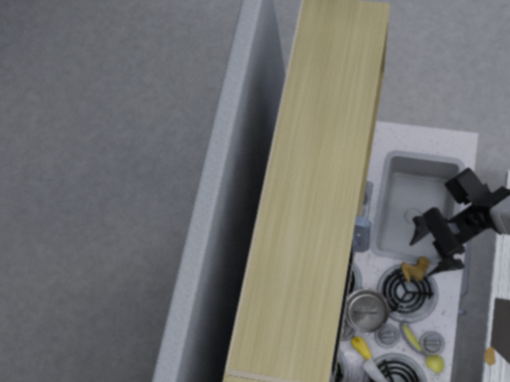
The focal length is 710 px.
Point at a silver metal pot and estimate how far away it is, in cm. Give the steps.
Position in the image: (366, 304)
Edges: (362, 332), (378, 291)
Apparent size = sqrt((378 - 362)^2 + (332 - 291)^2) = 44 px
Physical size: about 9.6 cm
Depth = focal length * physical size / apparent size = 710 * 9.6 / 44 = 154.9 cm
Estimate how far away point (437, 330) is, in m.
1.530
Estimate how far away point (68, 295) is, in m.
2.282
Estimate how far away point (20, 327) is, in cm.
226.4
